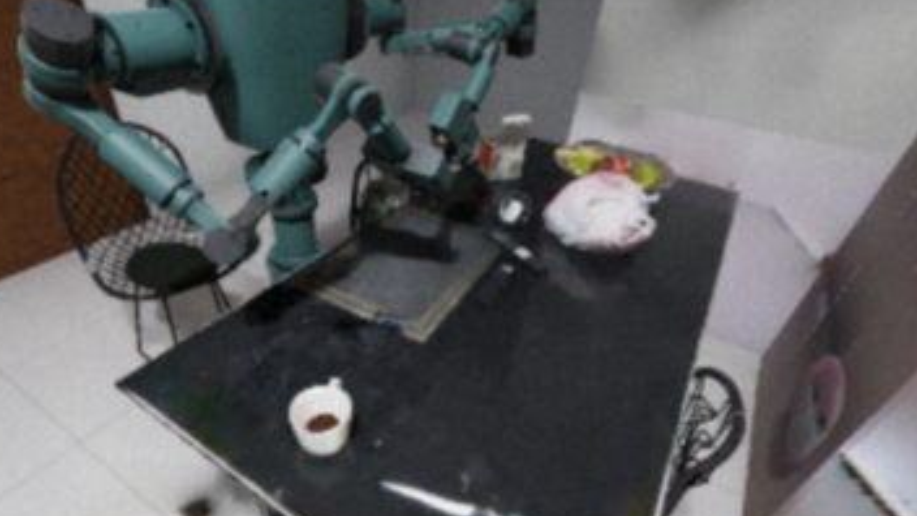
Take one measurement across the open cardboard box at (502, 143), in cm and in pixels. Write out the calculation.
Real size ≈ 19.5 cm
Edges: (495, 179), (508, 117)
Size in the image = √((508 - 495)² + (179 - 117)²) = 63 px
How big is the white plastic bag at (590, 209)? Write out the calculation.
Real size ≈ 24.4 cm
Edges: (554, 200), (656, 226)
Size in the image = √((656 - 554)² + (226 - 200)²) = 105 px
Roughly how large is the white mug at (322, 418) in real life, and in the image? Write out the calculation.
Real size ≈ 10.1 cm
Edges: (308, 388), (338, 449)
Size in the image = √((338 - 308)² + (449 - 388)²) = 68 px
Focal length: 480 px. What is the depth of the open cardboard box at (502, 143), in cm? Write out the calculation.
Distance from the camera = focal length × real size / size in the image = 480 × 19.5 / 63 = 148.6 cm
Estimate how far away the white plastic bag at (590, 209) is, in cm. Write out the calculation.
Distance from the camera = focal length × real size / size in the image = 480 × 24.4 / 105 = 111.5 cm
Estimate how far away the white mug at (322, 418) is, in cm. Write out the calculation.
Distance from the camera = focal length × real size / size in the image = 480 × 10.1 / 68 = 71.3 cm
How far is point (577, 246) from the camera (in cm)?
119.1
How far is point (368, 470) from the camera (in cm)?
68.6
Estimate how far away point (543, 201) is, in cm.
140.7
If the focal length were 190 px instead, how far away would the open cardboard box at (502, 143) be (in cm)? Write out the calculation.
Distance from the camera = focal length × real size / size in the image = 190 × 19.5 / 63 = 58.8 cm
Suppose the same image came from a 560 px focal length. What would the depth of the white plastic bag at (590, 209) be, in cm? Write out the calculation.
Distance from the camera = focal length × real size / size in the image = 560 × 24.4 / 105 = 130.1 cm
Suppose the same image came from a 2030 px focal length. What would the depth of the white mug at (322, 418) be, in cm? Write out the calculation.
Distance from the camera = focal length × real size / size in the image = 2030 × 10.1 / 68 = 301.5 cm
